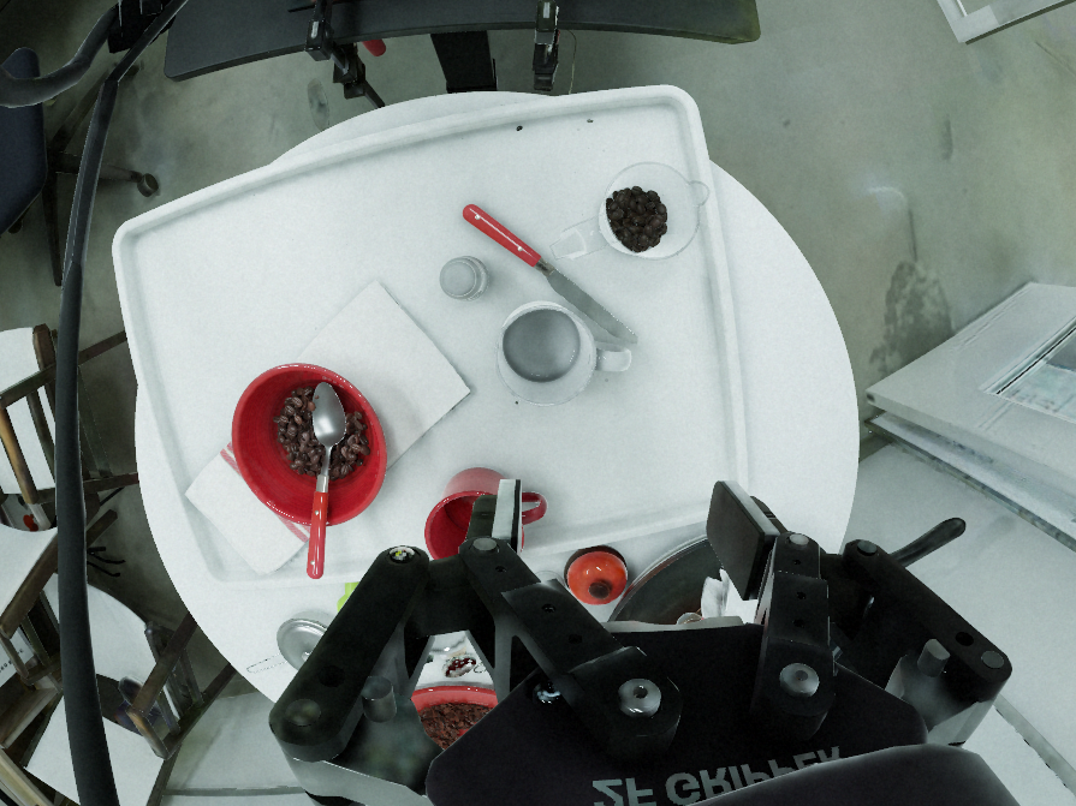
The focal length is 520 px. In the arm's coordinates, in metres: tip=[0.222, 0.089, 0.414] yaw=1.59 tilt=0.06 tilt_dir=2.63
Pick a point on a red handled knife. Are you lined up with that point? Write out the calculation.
Red handled knife: pixel (563, 281)
Going straight down, the gripper lands at: (550, 352)
Offset right in the image ~ 0.009 m
Offset up in the image ~ 0.068 m
Image right, in the arm's axes = (cos(yaw), sin(yaw)) = (cos(1.59), sin(1.59)) = (-0.019, 1.000)
Image up, in the arm's axes = (-sin(yaw), cos(yaw)) = (-1.000, -0.019)
Move = offset right * image right + offset up * image up = 0.009 * (-0.019, 1.000) + 0.068 * (-1.000, -0.019) = (-0.068, 0.008) m
New position = tip + move = (0.222, 0.089) + (-0.068, 0.008) = (0.154, 0.097) m
Length of the move = sqrt((-0.068)**2 + 0.008**2) = 0.068 m
Lined up (within 0.02 m)? 0.068 >= 0.02, so no
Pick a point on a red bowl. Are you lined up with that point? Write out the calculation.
Red bowl: pixel (253, 448)
Going straight down, the gripper lands at: (550, 352)
Offset right in the image ~ -0.299 m
Offset up in the image ~ -0.098 m
Image right, in the arm's axes = (cos(yaw), sin(yaw)) = (cos(1.59), sin(1.59)) = (-0.019, 1.000)
Image up, in the arm's axes = (-sin(yaw), cos(yaw)) = (-1.000, -0.019)
Move = offset right * image right + offset up * image up = -0.299 * (-0.019, 1.000) + (-0.098) * (-1.000, -0.019) = (0.104, -0.297) m
New position = tip + move = (0.222, 0.089) + (0.104, -0.297) = (0.326, -0.208) m
Length of the move = sqrt(0.104**2 + (-0.297)**2) = 0.315 m
Lined up (within 0.02 m)? 0.315 >= 0.02, so no
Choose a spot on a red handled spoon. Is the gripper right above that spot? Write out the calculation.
Red handled spoon: pixel (334, 419)
Going straight down, the gripper lands at: (550, 352)
Offset right in the image ~ -0.214 m
Offset up in the image ~ -0.071 m
Image right, in the arm's axes = (cos(yaw), sin(yaw)) = (cos(1.59), sin(1.59)) = (-0.019, 1.000)
Image up, in the arm's axes = (-sin(yaw), cos(yaw)) = (-1.000, -0.019)
Move = offset right * image right + offset up * image up = -0.214 * (-0.019, 1.000) + (-0.071) * (-1.000, -0.019) = (0.075, -0.213) m
New position = tip + move = (0.222, 0.089) + (0.075, -0.213) = (0.297, -0.124) m
Length of the move = sqrt(0.075**2 + (-0.213)**2) = 0.226 m
Lined up (within 0.02 m)? 0.226 >= 0.02, so no
